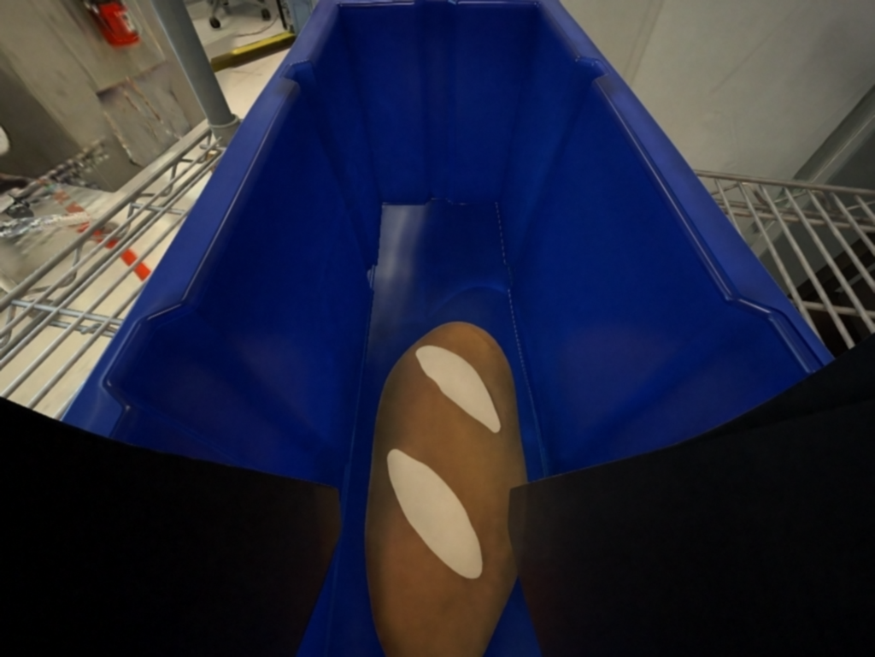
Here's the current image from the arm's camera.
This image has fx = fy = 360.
Aiming the tool tip at the brown bread loaf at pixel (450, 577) without moving forward requires 0.3 inches right and 1.8 inches down.
Moving straight along its axis, the tool tip reaches the level of the brown bread loaf after 0.8 inches.
Along the gripper's pointing direction, the spot at pixel (455, 404) lies ahead of the fingertips by 2.3 inches.
On the wrist cam picture, the spot at pixel (613, 256) is away from where the fingers aim, vertically, by 2.2 inches up.
Relative to the jaws, the side-to-side position of the spot at pixel (455, 404) is 0.4 inches right.
From the end effector fingertips to the spot at pixel (426, 72) it is 9.8 inches.
